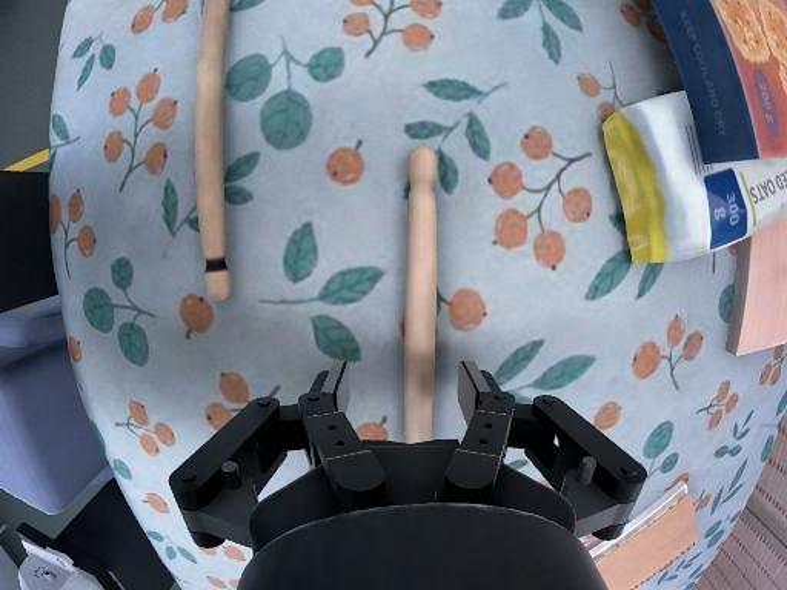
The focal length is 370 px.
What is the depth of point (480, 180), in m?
0.190
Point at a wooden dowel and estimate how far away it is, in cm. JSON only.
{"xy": [421, 358], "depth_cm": 19.3}
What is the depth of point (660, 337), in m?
0.209
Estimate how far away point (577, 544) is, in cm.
4.6
